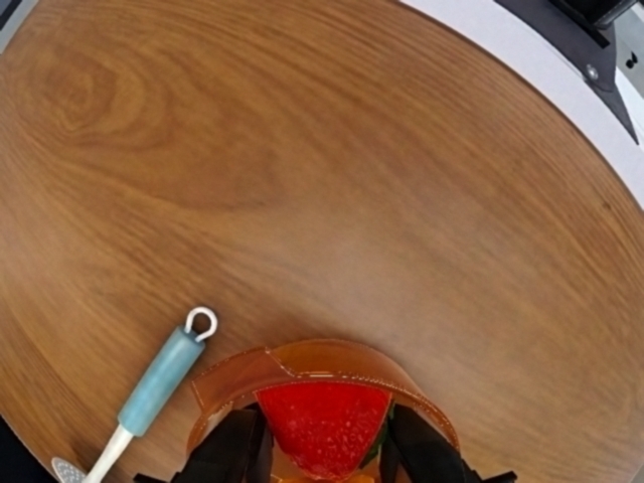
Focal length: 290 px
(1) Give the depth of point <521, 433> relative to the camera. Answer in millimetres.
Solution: ~103 mm
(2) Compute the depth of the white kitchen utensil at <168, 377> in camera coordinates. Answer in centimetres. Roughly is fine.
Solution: ~9 cm
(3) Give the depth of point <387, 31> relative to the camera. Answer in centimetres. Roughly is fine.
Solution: ~11 cm
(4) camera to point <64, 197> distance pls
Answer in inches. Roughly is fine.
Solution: ~4 in
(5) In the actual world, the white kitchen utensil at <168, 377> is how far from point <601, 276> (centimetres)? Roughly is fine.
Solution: ~21 cm
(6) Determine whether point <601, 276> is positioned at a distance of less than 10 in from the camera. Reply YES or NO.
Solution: YES
